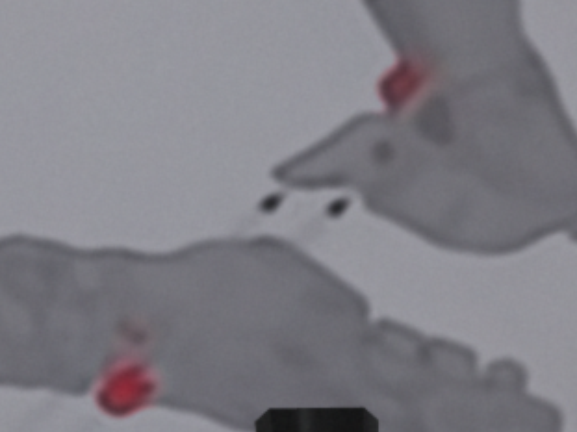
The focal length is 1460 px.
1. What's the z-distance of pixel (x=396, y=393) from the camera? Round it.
Approximately 14 cm.
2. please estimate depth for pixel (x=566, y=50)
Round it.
Approximately 12 cm.
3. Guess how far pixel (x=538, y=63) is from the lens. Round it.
Approximately 12 cm.
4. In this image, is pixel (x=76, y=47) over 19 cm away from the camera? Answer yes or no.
No.
